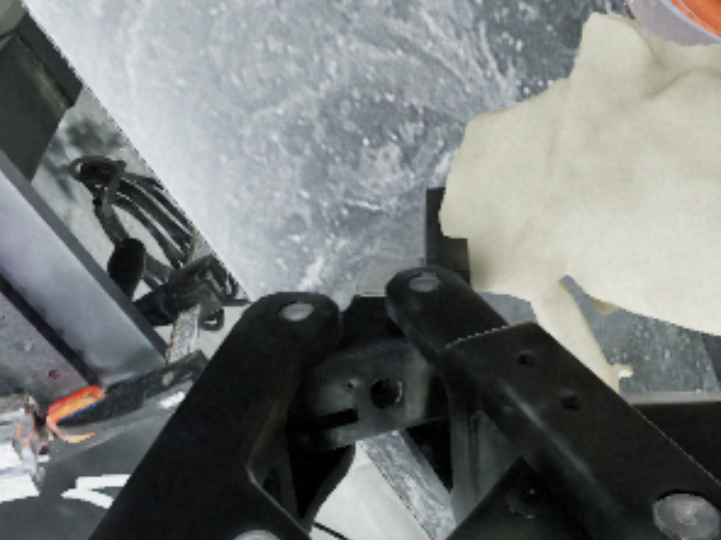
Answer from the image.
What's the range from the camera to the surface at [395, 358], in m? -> about 0.121 metres
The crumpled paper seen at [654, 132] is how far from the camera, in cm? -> about 12.8 centimetres
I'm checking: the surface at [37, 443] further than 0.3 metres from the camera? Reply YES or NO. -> YES
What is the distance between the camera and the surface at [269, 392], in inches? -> about 4.1 inches
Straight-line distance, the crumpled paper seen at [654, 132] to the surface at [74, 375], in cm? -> about 46.7 centimetres
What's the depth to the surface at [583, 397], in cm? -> about 9.0 centimetres
